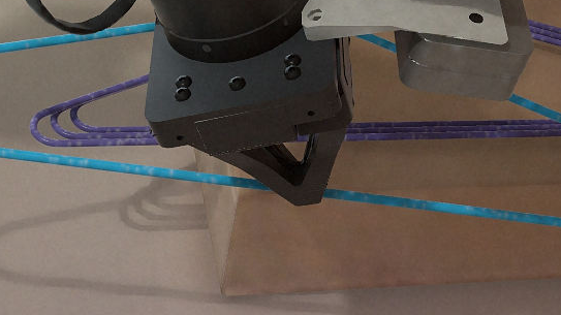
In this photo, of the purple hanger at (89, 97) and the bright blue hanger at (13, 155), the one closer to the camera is the bright blue hanger.
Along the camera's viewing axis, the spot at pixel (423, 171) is 568 millimeters out.
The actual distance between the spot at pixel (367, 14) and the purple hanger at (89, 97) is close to 220 millimeters.
